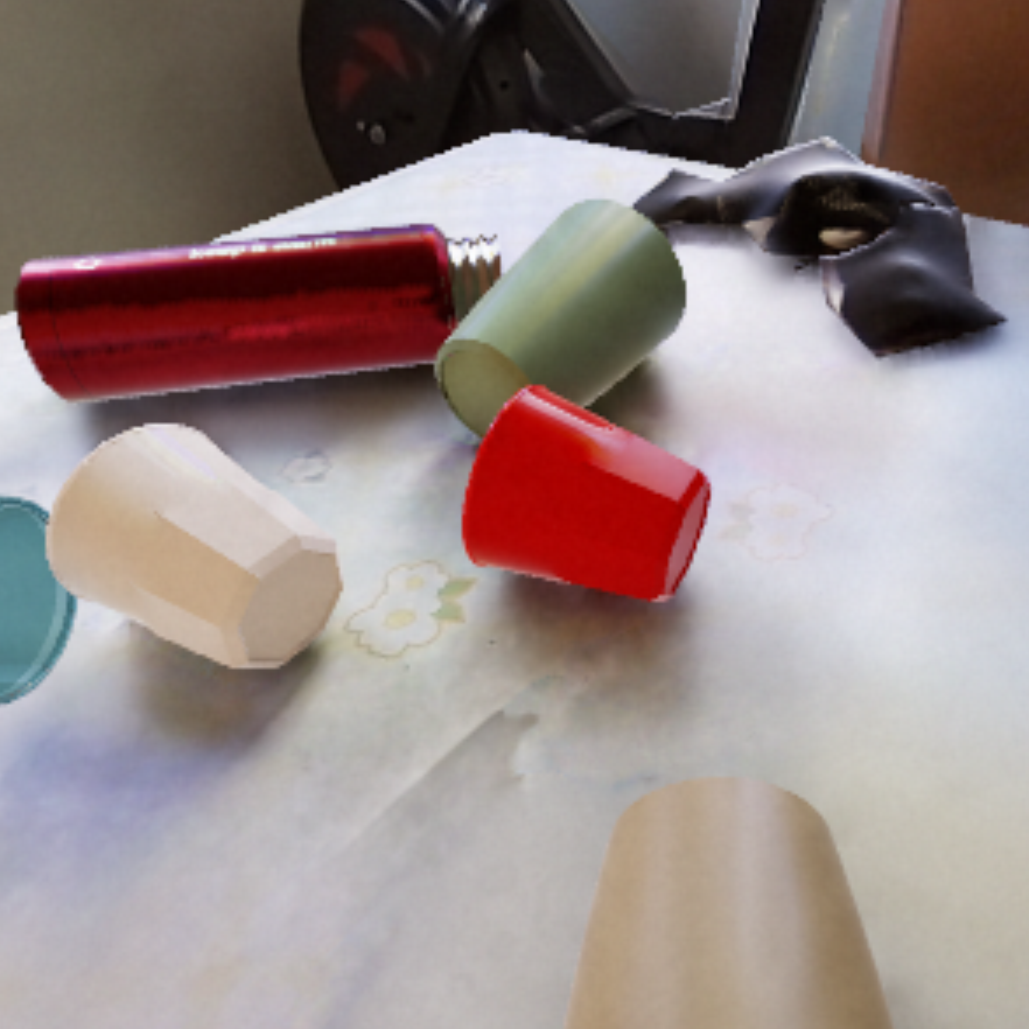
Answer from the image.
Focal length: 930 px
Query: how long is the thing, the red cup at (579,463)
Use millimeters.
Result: About 81mm
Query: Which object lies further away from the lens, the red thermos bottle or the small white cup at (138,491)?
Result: The red thermos bottle
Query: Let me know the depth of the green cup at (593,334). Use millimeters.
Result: About 372mm
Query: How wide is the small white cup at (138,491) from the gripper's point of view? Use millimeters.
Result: About 57mm
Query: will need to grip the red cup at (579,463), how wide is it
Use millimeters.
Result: About 54mm
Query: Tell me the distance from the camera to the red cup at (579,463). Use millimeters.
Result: About 287mm
